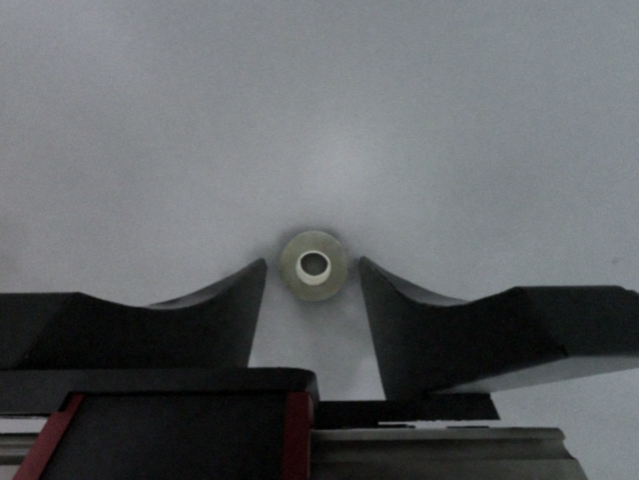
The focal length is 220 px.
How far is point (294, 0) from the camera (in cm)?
14.6
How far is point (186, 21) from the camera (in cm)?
14.8
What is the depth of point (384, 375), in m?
0.11
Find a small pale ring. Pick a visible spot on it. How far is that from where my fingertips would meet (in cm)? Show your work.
Where the fingertips would meet: at (311, 255), depth ≈ 14.5 cm
Small pale ring: at (331, 277), depth ≈ 15.1 cm
Ahead = object depth - fingertip depth = 15.1 - 14.5 = 0.6 cm
Right of the fingertips ≈ 1.4 cm
Down from the fingertips ≈ 1.6 cm
Straight-line distance = √(ahead² + right² + down²) = √(0.6² + 1.4² + 1.6²) = 2.2 cm
